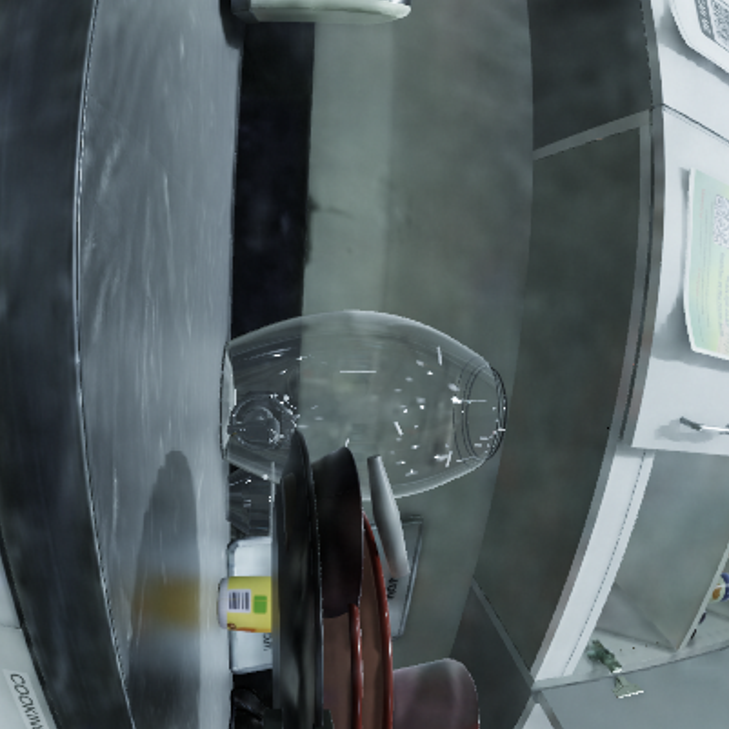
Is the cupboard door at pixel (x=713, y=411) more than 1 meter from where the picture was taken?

nope

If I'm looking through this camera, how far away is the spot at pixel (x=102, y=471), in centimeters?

14.2

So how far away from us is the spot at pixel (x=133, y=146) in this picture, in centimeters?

16.5

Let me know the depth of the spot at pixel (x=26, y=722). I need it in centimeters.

14.7

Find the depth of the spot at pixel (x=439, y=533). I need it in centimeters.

83.9

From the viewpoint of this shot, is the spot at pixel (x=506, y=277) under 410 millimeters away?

nope

